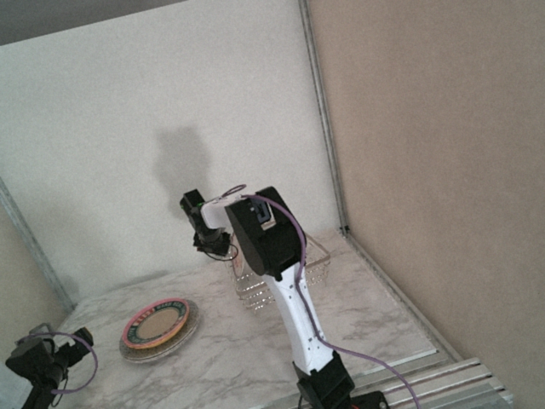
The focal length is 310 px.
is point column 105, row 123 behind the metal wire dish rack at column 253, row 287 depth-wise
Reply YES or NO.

YES

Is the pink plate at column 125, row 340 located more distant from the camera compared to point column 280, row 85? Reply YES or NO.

NO

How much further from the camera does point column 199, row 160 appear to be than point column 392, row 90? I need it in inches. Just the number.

19.8

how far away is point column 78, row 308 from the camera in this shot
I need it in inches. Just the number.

48.5

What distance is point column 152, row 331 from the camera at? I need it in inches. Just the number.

35.6

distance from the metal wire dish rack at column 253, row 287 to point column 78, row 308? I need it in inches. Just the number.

32.5

